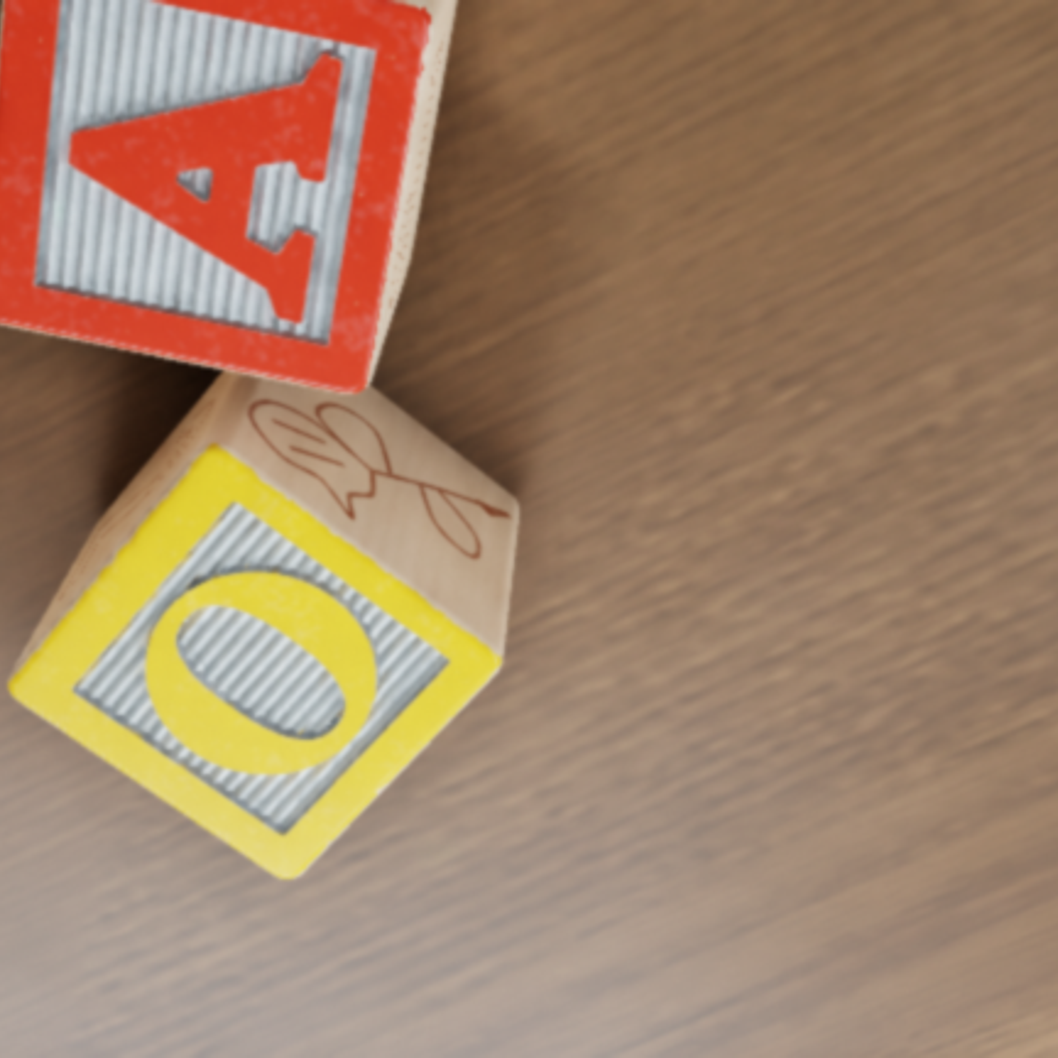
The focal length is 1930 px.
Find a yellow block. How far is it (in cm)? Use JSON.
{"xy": [314, 613], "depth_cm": 15.3}
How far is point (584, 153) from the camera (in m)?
0.167
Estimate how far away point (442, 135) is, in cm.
16.6
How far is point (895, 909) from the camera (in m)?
0.200
